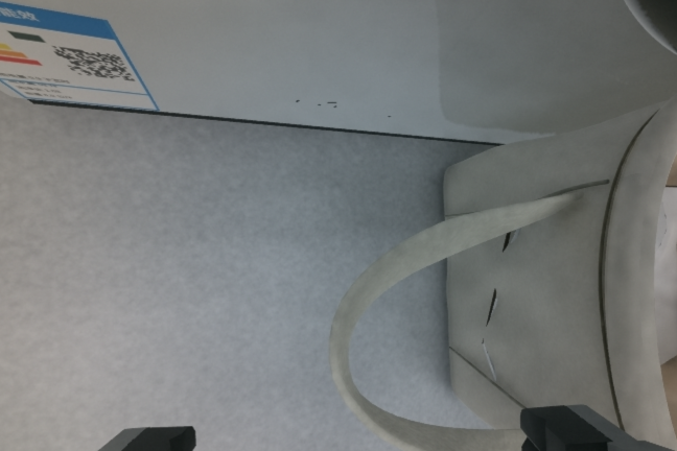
Prompt: aim check on point (434, 163), tolerance 2 inches
Response: No

Prompt: Please estimate how far point (434, 163) lies ahead of the gripper tips along its pointing axis. Use inches. Roughly is fine.
Response: 9 inches

Prompt: how far left right up down to get on point (254, 223)
Use inches. Roughly is fine.
Response: 3 inches left; 2 inches up

Prompt: how far do I still have to push forward to be even with point (1, 67)
Use inches. Roughly is fine.
Response: 3 inches

Prompt: What is the lateral distance, with direction, from the gripper tips to point (1, 67) in inches? Roughly is fine.
Response: 7 inches left

Prompt: For alignment with point (1, 67), how much vertical motion in the tool frame does the gripper need in inches? Roughly is fine.
Response: 5 inches up

Prompt: How much more must the gripper move forward for its fingers to be level with point (254, 223) in inches? Roughly is fine.
Response: 7 inches

